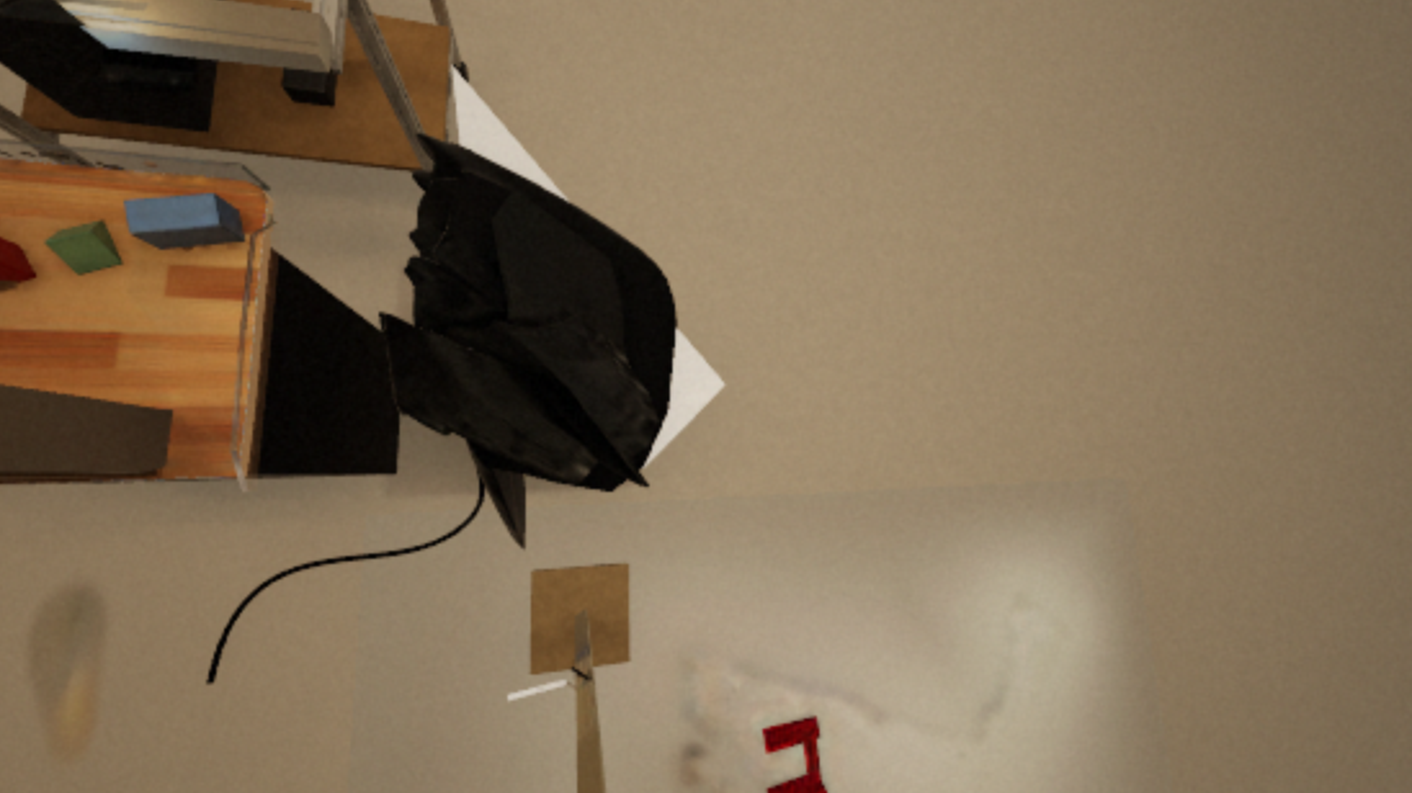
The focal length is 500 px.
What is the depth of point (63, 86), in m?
0.660
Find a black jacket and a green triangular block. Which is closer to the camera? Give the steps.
Black jacket: at (573, 320), depth ≈ 47.9 cm
Green triangular block: at (88, 245), depth ≈ 39.1 cm
Depths: 39.1 < 47.9
Answer: green triangular block
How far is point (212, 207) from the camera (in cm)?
40.3
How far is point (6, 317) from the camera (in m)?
0.383
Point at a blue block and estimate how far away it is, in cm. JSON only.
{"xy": [215, 222], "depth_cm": 40.2}
